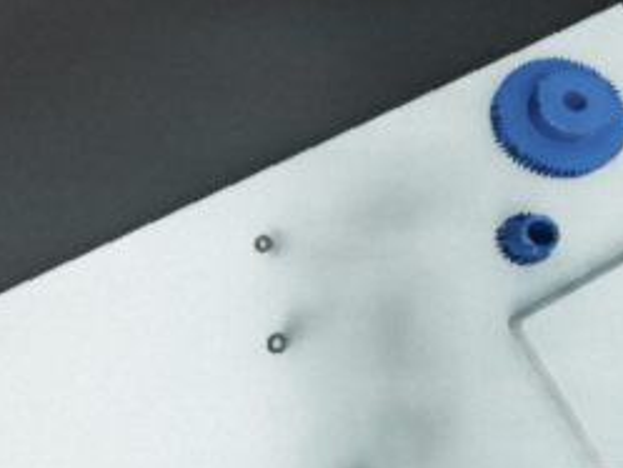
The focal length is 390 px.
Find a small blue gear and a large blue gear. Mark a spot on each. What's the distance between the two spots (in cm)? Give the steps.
Small blue gear: pixel (514, 236), depth ≈ 16.5 cm
Large blue gear: pixel (529, 106), depth ≈ 18.5 cm
Gap in the image plane ≈ 6.2 cm
Depth gap = 18.5 - 16.5 = 2.0 cm
Distance = √(gap in the image plane² + depth gap²) = √(6.2² + 2.0²) = 6.5 cm
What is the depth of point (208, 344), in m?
0.168
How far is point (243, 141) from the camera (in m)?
0.204
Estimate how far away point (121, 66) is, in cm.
22.0
